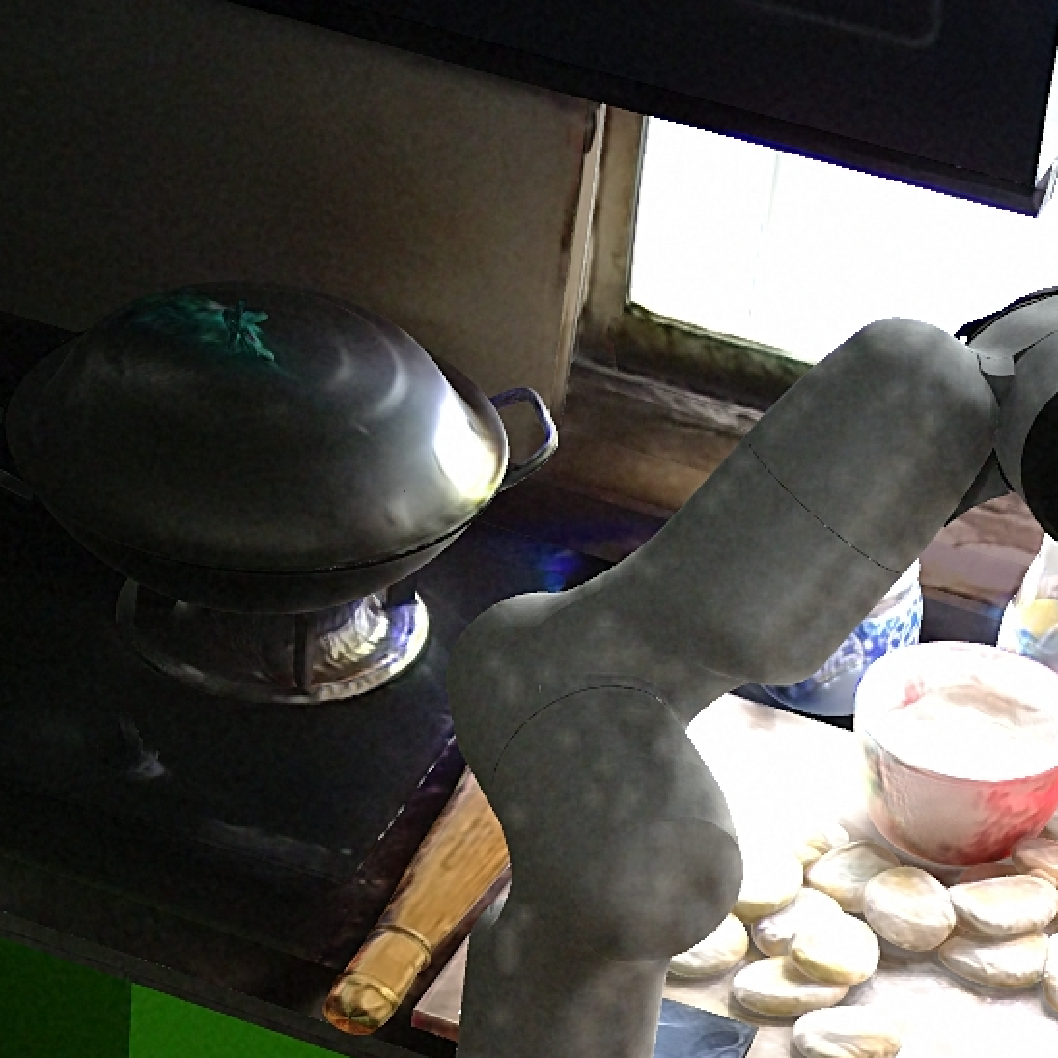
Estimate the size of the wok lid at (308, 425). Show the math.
Physical size ≈ 35.2 cm
Endpoints: (5, 425), (503, 425)
Apparent size = 503 − 5 = 498 px
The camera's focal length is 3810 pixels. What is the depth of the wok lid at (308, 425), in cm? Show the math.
Distance = focal length × physical size / apparent size = 3810 × 35.2 / 498 = 269.3 cm
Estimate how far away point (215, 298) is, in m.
2.722
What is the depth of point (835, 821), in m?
2.635
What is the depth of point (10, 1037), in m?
2.638
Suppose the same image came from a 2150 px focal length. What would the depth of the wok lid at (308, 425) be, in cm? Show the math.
Distance = focal length × physical size / apparent size = 2150 × 35.2 / 498 = 152.0 cm
